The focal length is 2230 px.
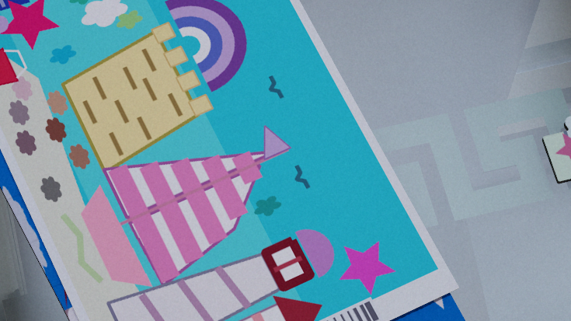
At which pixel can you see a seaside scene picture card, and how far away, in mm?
[93,63], 672 mm

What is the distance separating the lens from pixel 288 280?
2.121ft

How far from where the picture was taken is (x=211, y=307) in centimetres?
64.2

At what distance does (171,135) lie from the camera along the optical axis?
2.177 feet

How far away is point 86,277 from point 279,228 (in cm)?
5.8

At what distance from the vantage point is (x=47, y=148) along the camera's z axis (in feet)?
2.164

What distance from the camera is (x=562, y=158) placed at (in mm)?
668

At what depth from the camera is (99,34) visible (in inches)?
26.59

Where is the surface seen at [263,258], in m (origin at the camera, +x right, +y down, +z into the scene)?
(-0.006, 0.029, 0.649)

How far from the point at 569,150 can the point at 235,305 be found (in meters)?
0.113

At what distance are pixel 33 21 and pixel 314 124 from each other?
91mm

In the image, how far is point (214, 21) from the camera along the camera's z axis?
0.679 m

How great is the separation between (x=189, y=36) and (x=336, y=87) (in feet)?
0.156

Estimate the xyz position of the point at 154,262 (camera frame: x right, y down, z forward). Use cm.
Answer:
(-3.8, 3.0, 64.7)

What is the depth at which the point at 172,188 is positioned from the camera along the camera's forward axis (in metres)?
0.657
